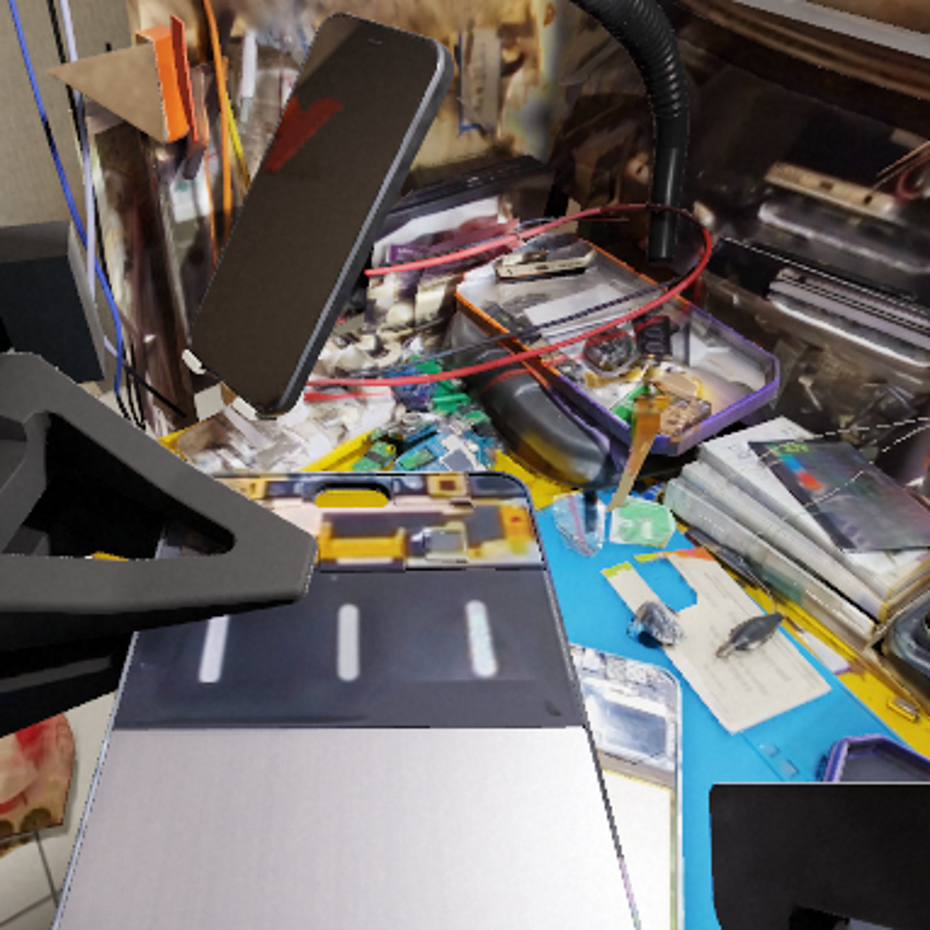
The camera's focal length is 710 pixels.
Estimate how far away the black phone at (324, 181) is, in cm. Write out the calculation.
True size ≈ 17.3 cm
Endpoints: (225, 385), (398, 29)
Apparent size = √((398 − 225)² + (385 − 29)²) = 396 px
Depth = focal length × true size ÷ apparent size = 710 × 17.3 ÷ 396 = 31.0 cm
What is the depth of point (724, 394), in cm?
35.8
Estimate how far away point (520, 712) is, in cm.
11.4
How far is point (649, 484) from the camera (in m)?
0.384
